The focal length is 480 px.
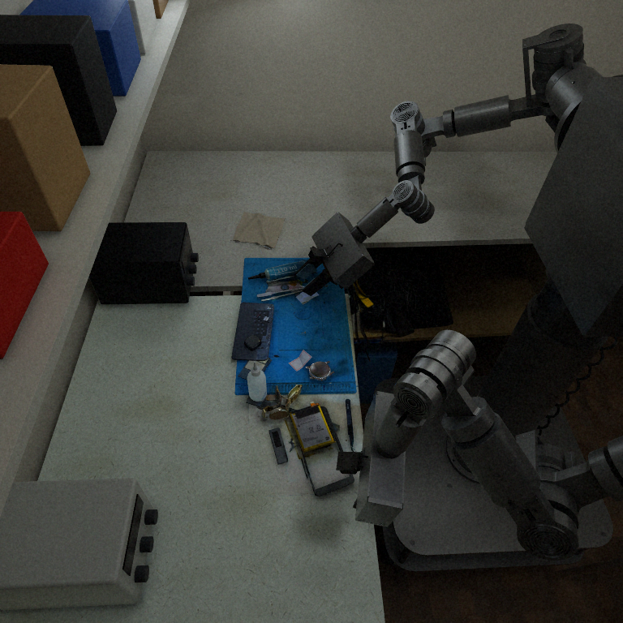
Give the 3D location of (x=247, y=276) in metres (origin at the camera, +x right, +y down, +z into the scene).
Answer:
(-0.155, -0.086, 1.167)

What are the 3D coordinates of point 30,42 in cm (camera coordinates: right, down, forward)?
(-36.3, -34.7, 61.7)

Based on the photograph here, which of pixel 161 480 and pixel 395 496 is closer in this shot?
pixel 395 496

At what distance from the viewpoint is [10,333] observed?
1.558 ft

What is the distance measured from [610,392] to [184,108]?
201.6 centimetres

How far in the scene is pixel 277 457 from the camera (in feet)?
2.827

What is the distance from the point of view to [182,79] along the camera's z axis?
4.573ft

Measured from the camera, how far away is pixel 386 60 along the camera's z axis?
138.1cm

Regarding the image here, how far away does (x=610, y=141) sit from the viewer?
2.288 ft

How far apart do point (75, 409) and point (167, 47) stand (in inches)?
29.55

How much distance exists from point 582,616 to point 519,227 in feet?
4.034

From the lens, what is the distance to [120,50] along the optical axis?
0.808m

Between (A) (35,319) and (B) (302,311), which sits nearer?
(A) (35,319)

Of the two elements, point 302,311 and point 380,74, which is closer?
point 302,311

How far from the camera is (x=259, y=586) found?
0.729m

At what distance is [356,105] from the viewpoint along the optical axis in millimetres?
1475

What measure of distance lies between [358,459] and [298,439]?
0.878 feet

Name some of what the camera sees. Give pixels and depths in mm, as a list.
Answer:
- black box [163, 268]: 1017 mm
- grey phone chassis [249, 311]: 1083 mm
- beige cloth [267, 232]: 1276 mm
- phone battery [307, 420]: 899 mm
